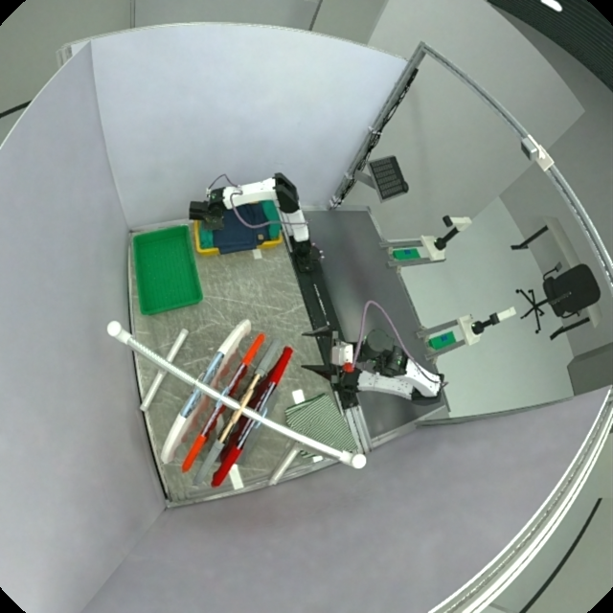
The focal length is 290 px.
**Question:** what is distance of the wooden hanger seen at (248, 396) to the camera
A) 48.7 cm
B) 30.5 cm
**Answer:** A

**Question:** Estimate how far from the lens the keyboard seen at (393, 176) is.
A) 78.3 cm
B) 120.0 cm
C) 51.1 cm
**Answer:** B

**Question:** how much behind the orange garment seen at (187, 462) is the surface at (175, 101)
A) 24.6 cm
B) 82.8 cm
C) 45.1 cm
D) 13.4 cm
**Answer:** D

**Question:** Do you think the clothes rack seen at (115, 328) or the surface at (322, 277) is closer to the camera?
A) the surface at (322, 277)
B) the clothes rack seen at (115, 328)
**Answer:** B

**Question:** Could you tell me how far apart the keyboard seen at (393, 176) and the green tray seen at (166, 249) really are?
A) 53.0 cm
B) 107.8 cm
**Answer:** B

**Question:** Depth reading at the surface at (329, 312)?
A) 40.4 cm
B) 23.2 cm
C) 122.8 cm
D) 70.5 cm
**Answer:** C

